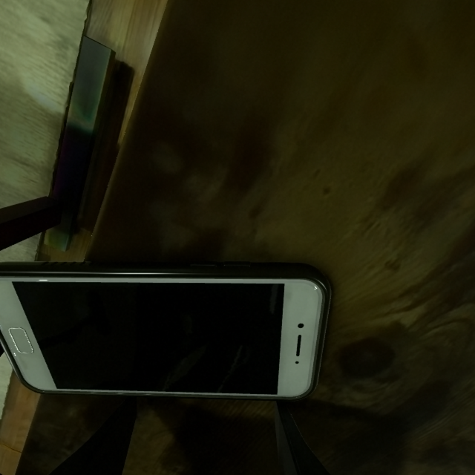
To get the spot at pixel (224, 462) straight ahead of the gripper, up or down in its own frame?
Move down.
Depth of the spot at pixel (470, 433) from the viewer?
It's 12.9 cm away.
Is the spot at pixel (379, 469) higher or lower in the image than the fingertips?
In the image, the spot at pixel (379, 469) appears lower than the fingertips.
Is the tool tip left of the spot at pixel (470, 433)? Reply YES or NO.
YES
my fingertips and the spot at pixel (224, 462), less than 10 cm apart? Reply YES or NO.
YES
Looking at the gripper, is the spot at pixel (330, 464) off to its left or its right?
Should be right.
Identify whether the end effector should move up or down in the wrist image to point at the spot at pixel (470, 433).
Down, as the camera sees it.
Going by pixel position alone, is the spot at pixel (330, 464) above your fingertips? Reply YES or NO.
NO.
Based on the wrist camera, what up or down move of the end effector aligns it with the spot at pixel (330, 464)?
5.4 cm down relative to the gripper axis.
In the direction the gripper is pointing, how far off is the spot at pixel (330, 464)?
It's 2.2 cm.
